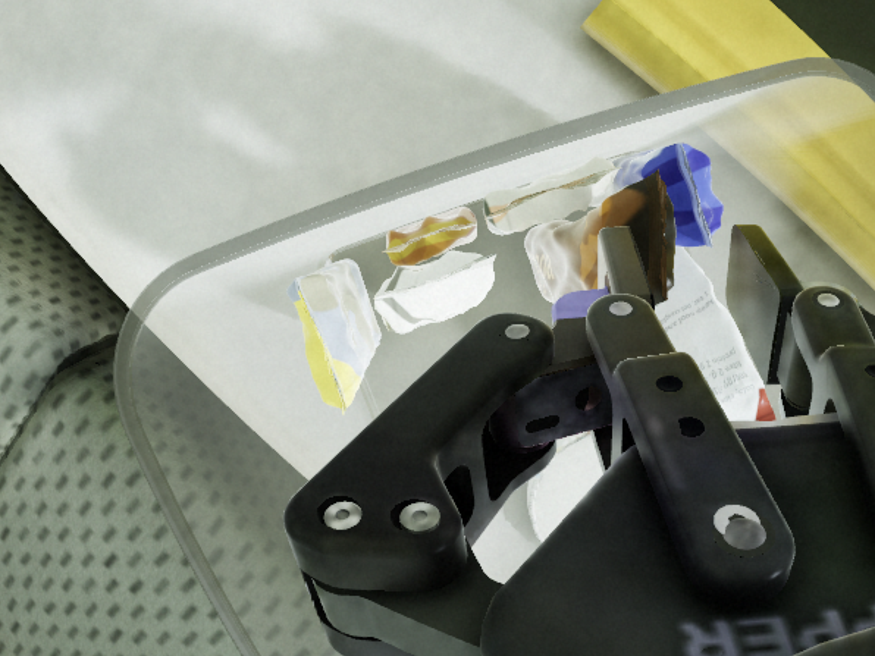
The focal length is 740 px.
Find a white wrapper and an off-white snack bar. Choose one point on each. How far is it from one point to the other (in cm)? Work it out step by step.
White wrapper: at (473, 279), depth ≈ 18.4 cm
Off-white snack bar: at (545, 195), depth ≈ 19.8 cm
Difference across the image ≈ 3.0 cm
Depth difference = 19.8 − 18.4 = 1.4 cm
Distance = √(difference across the image² + depth difference²) = √(3.0² + 1.4²) = 3.3 cm
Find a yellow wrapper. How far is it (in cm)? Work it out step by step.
Position in the image: (332, 333)
Edge pixels: (318, 270), (358, 389)
Apparent size = √((358 − 318)² + (389 − 270)²) = 126 px
Real size ≈ 3.5 cm
Distance from the camera = focal length × real size / apparent size = 740 × 3.5 / 126 = 20.6 cm
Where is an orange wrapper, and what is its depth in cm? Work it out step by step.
Position in the image: (433, 239)
Edge pixels: (387, 253), (475, 219)
Apparent size = √((475 − 387)² + (253 − 219)²) = 94 px
Real size ≈ 3.1 cm
Distance from the camera = focal length × real size / apparent size = 740 × 3.1 / 94 = 24.4 cm
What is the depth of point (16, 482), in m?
0.331
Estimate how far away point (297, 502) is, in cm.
8.8
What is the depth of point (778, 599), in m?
0.075
